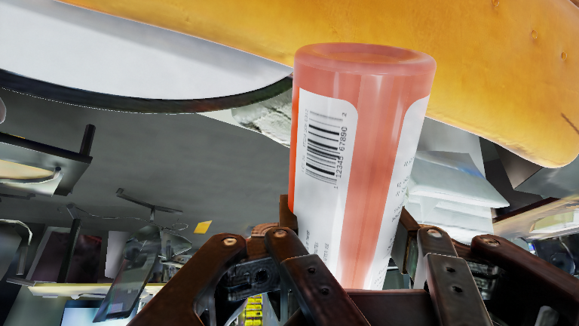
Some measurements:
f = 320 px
depth margin pixel column 419, row 32 over pixel column 328, row 189 - 57.6 centimetres.
farther object (pixel column 35, row 164 | pixel column 346, row 4) - Pixel column 35, row 164.
pixel column 555, row 281 vs pixel column 85, row 4 farther - Pixel column 85, row 4.
